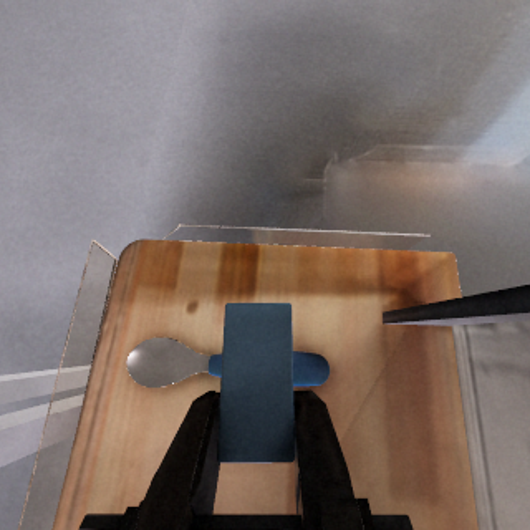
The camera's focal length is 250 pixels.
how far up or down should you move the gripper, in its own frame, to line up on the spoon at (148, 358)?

down by 2.6 cm

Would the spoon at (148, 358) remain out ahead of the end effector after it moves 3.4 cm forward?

yes

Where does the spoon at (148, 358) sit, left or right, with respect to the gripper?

left

